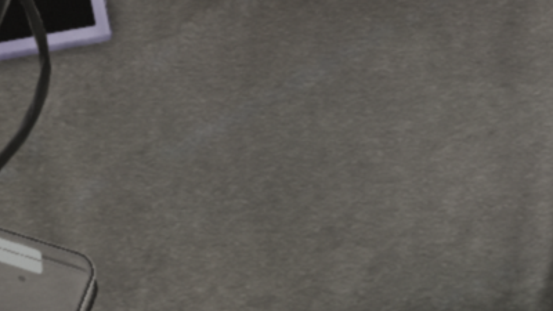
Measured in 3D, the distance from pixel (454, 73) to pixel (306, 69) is 0.070 m.
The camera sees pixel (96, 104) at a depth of 1.150 m.
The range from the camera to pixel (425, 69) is 1.162 m.
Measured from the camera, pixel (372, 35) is 1.169 m away.
